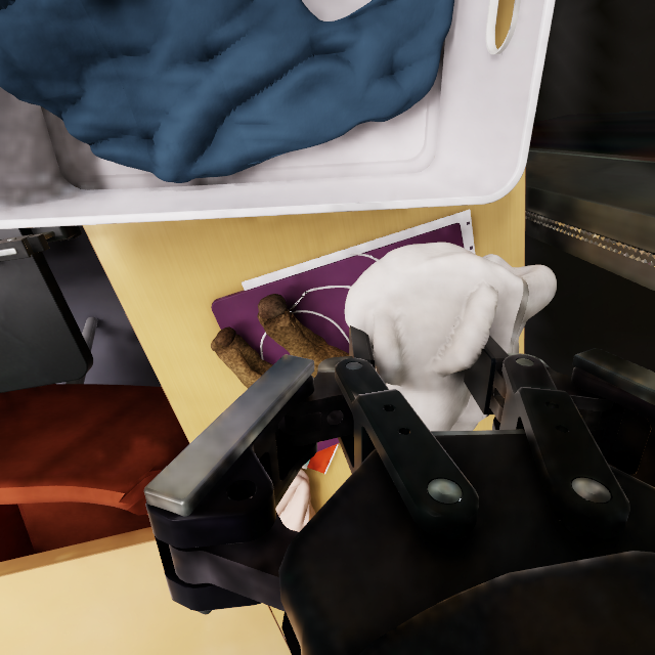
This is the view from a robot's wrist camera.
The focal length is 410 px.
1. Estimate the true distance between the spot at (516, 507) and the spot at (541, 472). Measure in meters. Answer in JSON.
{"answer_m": 0.010}
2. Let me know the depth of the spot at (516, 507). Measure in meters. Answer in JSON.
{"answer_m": 0.076}
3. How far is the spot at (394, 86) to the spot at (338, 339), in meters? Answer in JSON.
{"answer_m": 0.264}
